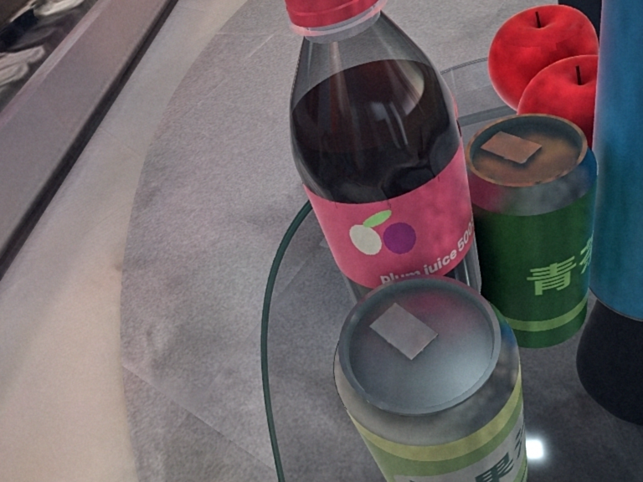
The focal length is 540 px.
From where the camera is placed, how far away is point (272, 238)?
3.346ft

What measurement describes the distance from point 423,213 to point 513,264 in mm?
72

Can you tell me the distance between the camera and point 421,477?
7.58 inches

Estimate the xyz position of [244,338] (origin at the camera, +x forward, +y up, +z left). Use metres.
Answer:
(0.871, -0.159, 0.125)

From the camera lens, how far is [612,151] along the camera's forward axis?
0.229 meters

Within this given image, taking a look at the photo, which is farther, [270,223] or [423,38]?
[423,38]

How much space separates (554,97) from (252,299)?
68.4 centimetres

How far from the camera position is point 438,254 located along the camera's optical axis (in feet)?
0.691

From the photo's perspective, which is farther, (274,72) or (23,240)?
(274,72)

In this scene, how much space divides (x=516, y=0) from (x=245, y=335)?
109.8cm

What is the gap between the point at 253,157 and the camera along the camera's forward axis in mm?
1234

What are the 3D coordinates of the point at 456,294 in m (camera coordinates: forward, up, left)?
(0.198, -0.020, -0.050)

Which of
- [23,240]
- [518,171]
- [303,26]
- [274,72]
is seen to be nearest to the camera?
[303,26]

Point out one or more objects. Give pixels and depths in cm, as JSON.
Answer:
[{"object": "dark drink bottle", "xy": [352, 94], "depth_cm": 16.9}, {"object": "light green can", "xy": [429, 409], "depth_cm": 16.7}]

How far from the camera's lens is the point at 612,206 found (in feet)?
0.813

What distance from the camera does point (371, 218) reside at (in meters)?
0.193

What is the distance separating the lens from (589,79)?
0.325 m

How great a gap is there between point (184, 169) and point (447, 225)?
3.818 ft
